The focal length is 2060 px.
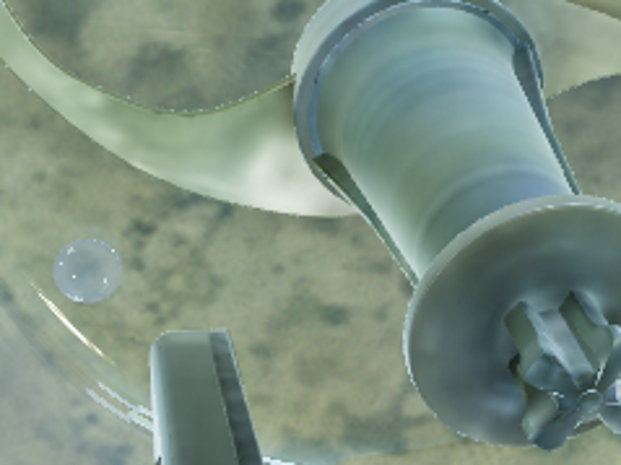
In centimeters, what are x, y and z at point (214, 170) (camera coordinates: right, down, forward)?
(-1.1, -0.7, 23.8)

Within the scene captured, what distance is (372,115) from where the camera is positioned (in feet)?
0.727

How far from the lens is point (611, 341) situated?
0.606ft

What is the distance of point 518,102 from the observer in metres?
0.219

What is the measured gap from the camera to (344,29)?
22.9cm

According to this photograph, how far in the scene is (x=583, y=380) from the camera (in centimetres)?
18.5

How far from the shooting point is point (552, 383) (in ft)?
0.606

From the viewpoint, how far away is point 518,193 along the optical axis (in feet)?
0.660

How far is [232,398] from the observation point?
149mm

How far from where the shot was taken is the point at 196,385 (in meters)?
0.152

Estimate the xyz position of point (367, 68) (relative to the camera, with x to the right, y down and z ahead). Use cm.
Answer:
(0.6, -1.8, 22.6)

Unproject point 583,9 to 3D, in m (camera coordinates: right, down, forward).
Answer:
(0.031, -0.026, 0.237)
